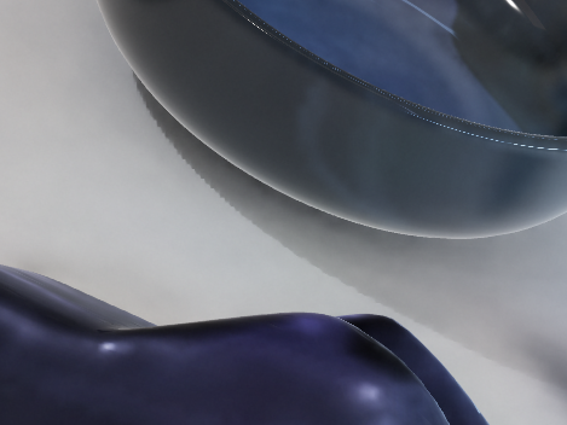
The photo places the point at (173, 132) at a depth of one hundred one centimetres.
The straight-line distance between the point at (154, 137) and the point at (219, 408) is eighteen centimetres.
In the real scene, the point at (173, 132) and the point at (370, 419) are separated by eighteen centimetres, point to point.
